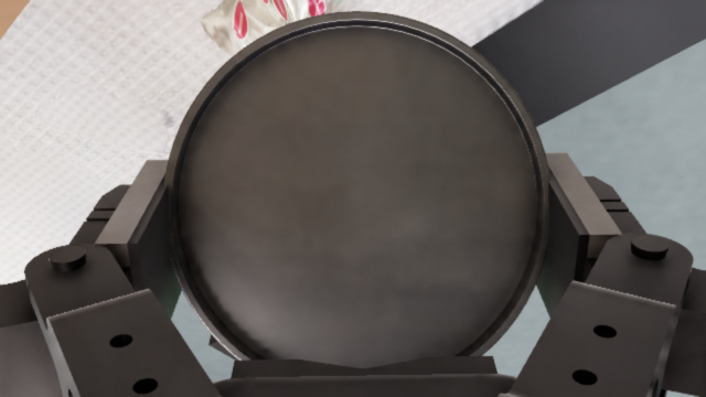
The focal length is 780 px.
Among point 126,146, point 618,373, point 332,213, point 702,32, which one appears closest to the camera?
point 618,373

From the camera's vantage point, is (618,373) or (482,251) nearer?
(618,373)

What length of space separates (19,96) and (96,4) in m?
0.11

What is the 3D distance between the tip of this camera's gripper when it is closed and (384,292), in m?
0.02

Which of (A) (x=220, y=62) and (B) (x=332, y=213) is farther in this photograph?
(A) (x=220, y=62)

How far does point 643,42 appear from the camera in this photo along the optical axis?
1.16m

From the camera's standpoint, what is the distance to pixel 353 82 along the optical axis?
5.51 inches

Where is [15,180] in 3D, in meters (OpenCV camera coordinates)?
(-0.256, -0.014, 0.593)

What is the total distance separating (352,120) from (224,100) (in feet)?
0.08

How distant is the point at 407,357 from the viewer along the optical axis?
14.1 centimetres

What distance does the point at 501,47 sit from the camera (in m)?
1.18

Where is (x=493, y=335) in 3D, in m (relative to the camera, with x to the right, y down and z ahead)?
(0.025, 0.024, 0.138)

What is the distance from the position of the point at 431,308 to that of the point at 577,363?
0.06 m

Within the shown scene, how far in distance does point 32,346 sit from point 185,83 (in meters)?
0.42

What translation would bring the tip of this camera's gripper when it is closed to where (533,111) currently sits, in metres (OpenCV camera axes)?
(0.294, -0.142, 1.116)

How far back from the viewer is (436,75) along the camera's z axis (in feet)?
0.46

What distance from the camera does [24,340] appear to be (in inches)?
4.24

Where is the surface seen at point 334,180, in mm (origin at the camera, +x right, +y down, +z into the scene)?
(-3, -3, 140)

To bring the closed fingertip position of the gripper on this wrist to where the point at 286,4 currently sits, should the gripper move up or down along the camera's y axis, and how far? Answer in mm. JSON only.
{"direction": "up", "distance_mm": 91}

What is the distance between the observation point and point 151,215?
5.00 inches

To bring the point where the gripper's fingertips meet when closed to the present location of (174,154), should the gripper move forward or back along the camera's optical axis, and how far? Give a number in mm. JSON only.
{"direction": "back", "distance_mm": 19}

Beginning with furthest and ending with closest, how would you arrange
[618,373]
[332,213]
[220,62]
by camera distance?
[220,62], [332,213], [618,373]

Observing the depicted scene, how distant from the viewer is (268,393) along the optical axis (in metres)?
0.09

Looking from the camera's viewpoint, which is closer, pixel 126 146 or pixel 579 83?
pixel 126 146

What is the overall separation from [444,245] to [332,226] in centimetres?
2.0

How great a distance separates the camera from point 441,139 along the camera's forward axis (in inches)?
5.50

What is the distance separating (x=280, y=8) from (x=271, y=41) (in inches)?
9.58
